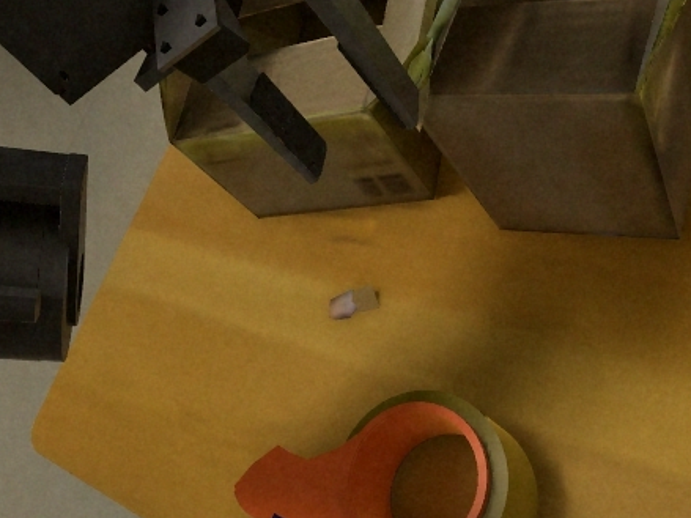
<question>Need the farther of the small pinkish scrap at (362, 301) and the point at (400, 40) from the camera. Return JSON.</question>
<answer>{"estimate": "small pinkish scrap at (362, 301)"}</answer>
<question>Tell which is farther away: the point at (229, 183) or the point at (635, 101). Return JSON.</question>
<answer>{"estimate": "point at (229, 183)"}</answer>
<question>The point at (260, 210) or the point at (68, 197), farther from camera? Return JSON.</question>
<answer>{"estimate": "point at (260, 210)"}</answer>
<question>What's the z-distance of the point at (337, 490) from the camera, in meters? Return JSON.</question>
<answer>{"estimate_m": 0.42}</answer>
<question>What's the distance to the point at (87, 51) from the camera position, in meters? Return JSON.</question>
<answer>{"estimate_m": 0.29}</answer>
